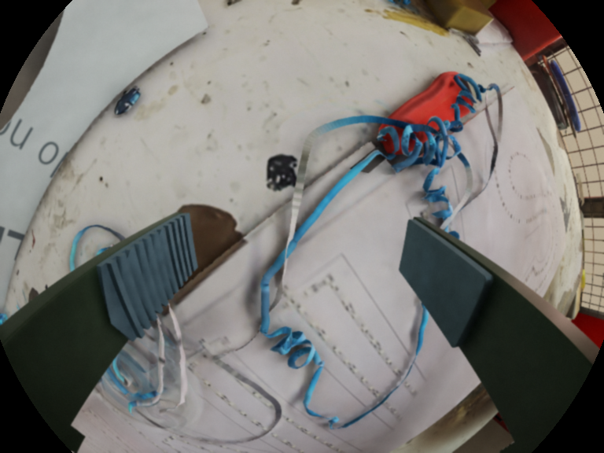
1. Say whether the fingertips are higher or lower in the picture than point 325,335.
higher
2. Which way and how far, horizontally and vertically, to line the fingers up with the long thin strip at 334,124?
24 mm to the right, 54 mm up
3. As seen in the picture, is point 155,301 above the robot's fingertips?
no
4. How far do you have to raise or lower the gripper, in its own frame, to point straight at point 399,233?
26 mm down
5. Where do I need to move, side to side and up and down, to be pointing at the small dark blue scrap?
160 mm to the left, 107 mm up
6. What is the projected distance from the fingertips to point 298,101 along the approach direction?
112 mm
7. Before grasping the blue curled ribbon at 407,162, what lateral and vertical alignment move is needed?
81 mm to the right, 31 mm up
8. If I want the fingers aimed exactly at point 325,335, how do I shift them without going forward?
21 mm to the right, 103 mm down
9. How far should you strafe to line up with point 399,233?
81 mm to the right
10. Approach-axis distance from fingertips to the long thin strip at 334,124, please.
76 mm
